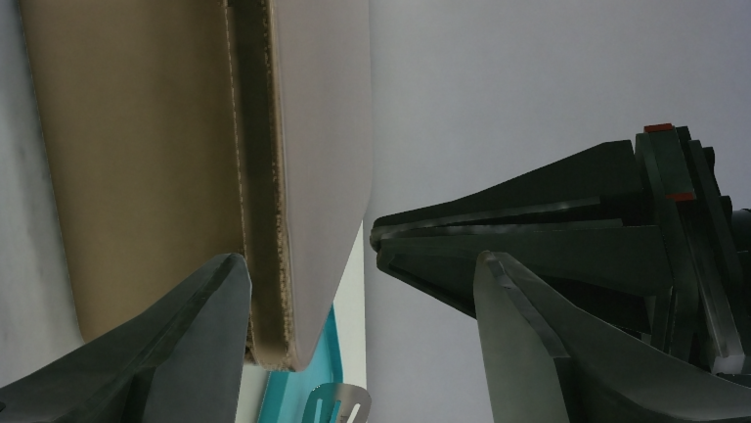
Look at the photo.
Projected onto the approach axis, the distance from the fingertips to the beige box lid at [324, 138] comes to 3.3 inches.
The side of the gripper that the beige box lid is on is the left.
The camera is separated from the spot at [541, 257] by 7.8 inches.
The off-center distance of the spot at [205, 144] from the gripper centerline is 1.6 inches left.
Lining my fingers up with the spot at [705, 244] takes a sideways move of 3.6 inches right.
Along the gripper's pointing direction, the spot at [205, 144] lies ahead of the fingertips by 1.9 inches.
